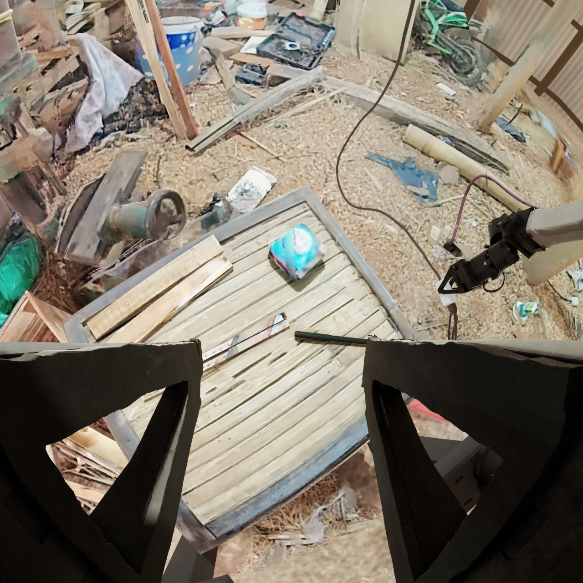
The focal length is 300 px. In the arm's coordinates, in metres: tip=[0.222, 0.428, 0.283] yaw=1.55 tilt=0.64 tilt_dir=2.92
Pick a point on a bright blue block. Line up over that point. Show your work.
Bright blue block: at (294, 245)
Going straight down, the gripper lands at: (254, 389)
Offset right in the picture ≈ 0.042 m
Offset up in the picture ≈ 0.176 m
Picture right, in the arm's axes = (cos(yaw), sin(yaw)) = (cos(1.55), sin(1.55)) = (0.021, 1.000)
Picture up, in the arm's axes = (-sin(yaw), cos(yaw)) = (-1.000, 0.021)
Move = offset right × picture right + offset up × picture up = 0.042 × (0.021, 1.000) + 0.176 × (-1.000, 0.021) = (-0.175, 0.046) m
New position = tip + move = (0.222, 0.428) + (-0.175, 0.046) = (0.047, 0.474) m
Distance to move = √((-0.175)² + 0.046²) = 0.181 m
Lined up before the move (within 0.02 m)? 0.181 ≥ 0.02, so no
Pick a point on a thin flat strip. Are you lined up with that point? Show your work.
Thin flat strip: at (226, 355)
Going straight down, the gripper lands at: (254, 389)
Offset right in the picture ≈ -0.035 m
Offset up in the picture ≈ 0.038 m
Picture right, in the arm's axes = (cos(yaw), sin(yaw)) = (cos(1.55), sin(1.55)) = (0.021, 1.000)
Picture up, in the arm's axes = (-sin(yaw), cos(yaw)) = (-1.000, 0.021)
Move = offset right × picture right + offset up × picture up = -0.035 × (0.021, 1.000) + 0.038 × (-1.000, 0.021) = (-0.039, -0.034) m
New position = tip + move = (0.222, 0.428) + (-0.039, -0.034) = (0.183, 0.394) m
Distance to move = √((-0.039)² + (-0.034)²) = 0.052 m
Lined up (within 0.02 m)? 0.052 ≥ 0.02, so no
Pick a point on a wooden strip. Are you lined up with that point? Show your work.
Wooden strip: at (114, 311)
Going straight down, the gripper lands at: (254, 389)
Offset right in the picture ≈ -0.180 m
Offset up in the picture ≈ 0.080 m
Picture right, in the arm's axes = (cos(yaw), sin(yaw)) = (cos(1.55), sin(1.55)) = (0.021, 1.000)
Picture up, in the arm's axes = (-sin(yaw), cos(yaw)) = (-1.000, 0.021)
Move = offset right × picture right + offset up × picture up = -0.180 × (0.021, 1.000) + 0.080 × (-1.000, 0.021) = (-0.084, -0.178) m
New position = tip + move = (0.222, 0.428) + (-0.084, -0.178) = (0.138, 0.250) m
Distance to move = √((-0.084)² + (-0.178)²) = 0.197 m
Lined up (within 0.02 m)? 0.197 ≥ 0.02, so no
